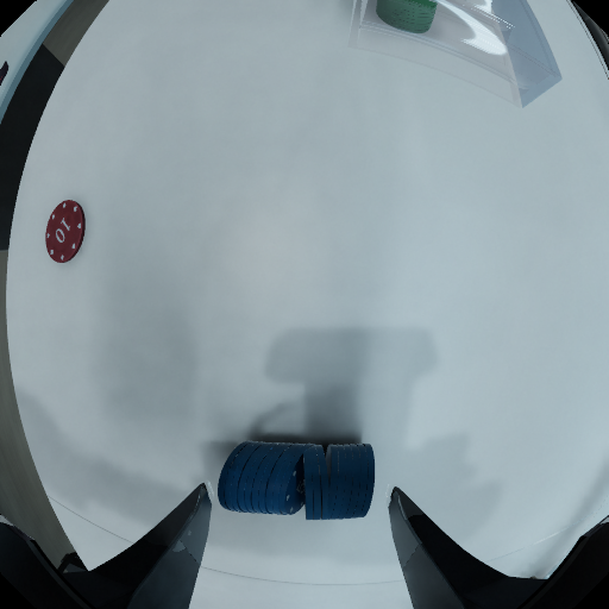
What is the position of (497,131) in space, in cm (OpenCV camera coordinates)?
(11.7, -10.4, 11.7)

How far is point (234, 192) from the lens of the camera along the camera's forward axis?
0.12m

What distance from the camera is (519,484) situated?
141 mm

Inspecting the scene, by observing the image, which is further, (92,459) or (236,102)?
(92,459)

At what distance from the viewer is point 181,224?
124 mm

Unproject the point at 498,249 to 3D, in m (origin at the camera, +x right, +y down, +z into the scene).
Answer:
(0.106, -0.030, 0.124)

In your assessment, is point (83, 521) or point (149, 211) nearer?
point (149, 211)

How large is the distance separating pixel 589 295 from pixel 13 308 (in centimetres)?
42.5

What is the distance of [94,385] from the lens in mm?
133

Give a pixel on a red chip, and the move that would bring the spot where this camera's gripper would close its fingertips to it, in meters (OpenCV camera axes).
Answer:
(64, 234), offset (-0.142, -0.122, 0.026)

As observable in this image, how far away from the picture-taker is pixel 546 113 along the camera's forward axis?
114mm

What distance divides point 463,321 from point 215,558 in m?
0.24

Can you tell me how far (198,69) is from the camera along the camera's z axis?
4.50 inches

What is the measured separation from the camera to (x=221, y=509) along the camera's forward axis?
0.462ft

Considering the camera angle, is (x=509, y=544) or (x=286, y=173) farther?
(x=509, y=544)

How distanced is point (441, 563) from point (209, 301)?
0.460 feet

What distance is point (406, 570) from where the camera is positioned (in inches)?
2.59

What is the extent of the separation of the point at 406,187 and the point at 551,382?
162mm
